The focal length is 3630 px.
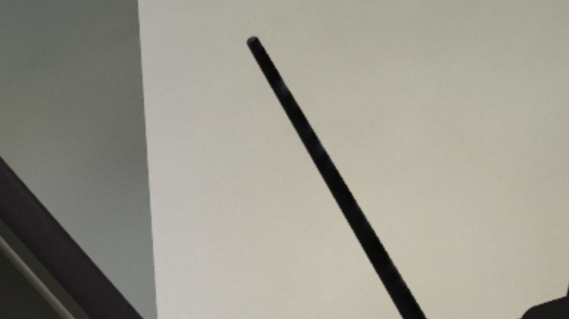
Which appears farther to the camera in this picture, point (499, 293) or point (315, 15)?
point (315, 15)

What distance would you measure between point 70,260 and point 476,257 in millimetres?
565

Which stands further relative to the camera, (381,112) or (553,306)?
(381,112)

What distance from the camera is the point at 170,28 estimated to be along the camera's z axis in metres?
1.658

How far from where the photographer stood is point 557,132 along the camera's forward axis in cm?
148.6

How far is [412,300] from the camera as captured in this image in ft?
4.099

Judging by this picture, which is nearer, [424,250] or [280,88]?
[280,88]

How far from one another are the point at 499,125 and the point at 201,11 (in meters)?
0.202

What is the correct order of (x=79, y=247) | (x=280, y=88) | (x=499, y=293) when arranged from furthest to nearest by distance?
(x=79, y=247), (x=499, y=293), (x=280, y=88)

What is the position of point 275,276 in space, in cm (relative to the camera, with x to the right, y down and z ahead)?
(-0.4, 4.9, 151.7)

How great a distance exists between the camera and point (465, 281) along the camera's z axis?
1.459 m

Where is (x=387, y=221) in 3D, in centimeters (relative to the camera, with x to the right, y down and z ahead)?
(4.2, 2.6, 150.4)

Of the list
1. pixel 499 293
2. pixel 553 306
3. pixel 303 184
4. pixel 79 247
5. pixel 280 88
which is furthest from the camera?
pixel 79 247

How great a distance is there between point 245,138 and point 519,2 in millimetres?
135

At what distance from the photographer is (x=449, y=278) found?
1.464m

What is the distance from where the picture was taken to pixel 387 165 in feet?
5.006

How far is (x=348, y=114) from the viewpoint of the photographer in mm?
1558

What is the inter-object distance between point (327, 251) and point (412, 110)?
7.5 centimetres

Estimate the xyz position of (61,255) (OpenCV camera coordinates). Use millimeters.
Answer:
(-122, 53, 1985)

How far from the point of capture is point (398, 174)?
1.519m

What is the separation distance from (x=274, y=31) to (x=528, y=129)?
0.168 metres

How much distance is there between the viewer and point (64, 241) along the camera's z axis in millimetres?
1998

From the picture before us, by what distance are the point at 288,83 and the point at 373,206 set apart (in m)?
0.100
